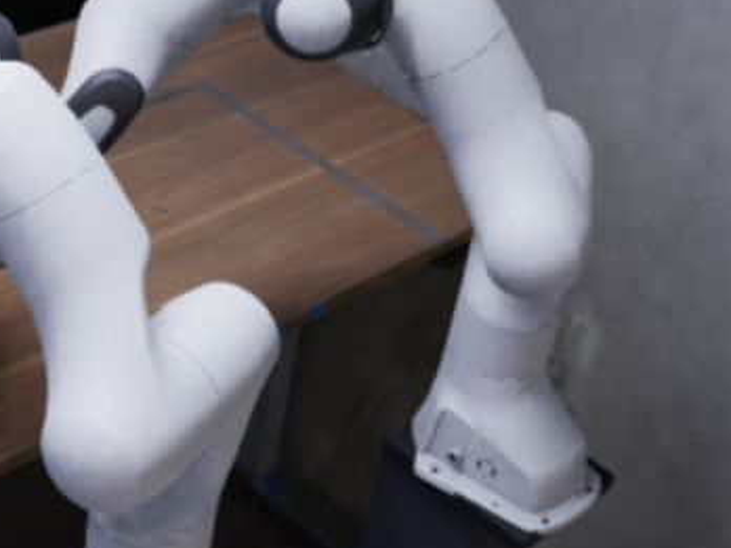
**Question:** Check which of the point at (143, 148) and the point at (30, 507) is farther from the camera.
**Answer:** The point at (30, 507)

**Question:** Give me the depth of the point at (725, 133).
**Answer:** 6.8 ft

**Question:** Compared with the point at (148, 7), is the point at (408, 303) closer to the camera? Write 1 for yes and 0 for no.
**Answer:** 0

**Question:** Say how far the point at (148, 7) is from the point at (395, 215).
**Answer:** 2.6 ft

